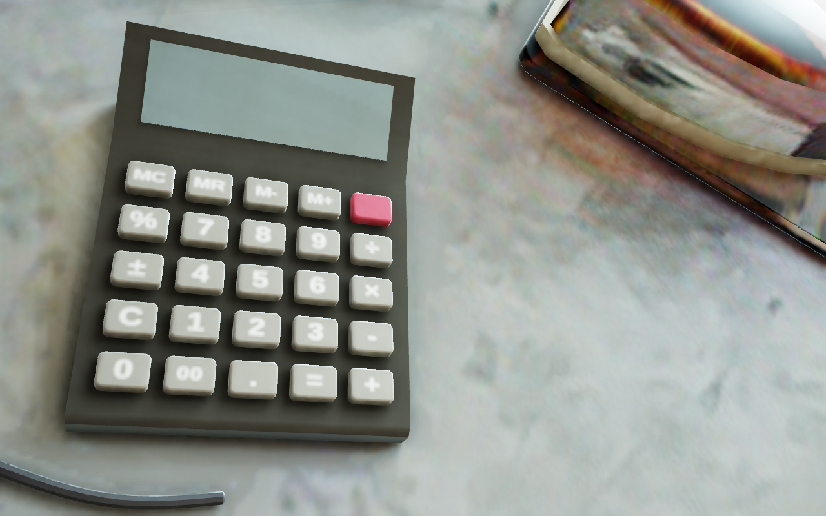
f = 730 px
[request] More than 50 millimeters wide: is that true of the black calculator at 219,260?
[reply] yes
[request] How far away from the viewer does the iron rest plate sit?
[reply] about 391 millimeters
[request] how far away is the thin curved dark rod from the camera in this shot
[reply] about 231 millimeters
